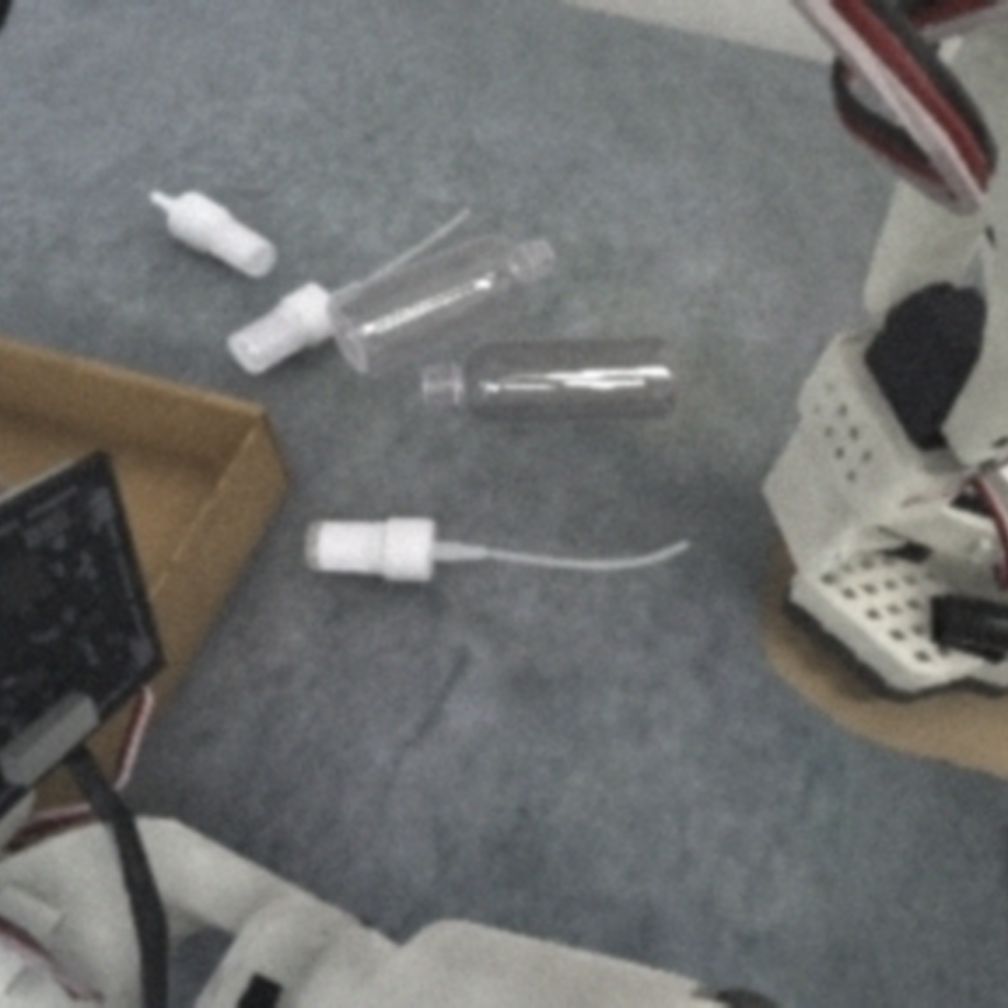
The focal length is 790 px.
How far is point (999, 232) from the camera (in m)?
0.161
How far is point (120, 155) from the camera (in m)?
0.412
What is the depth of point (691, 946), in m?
0.251
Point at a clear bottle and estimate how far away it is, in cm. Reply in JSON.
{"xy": [453, 302], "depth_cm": 34.4}
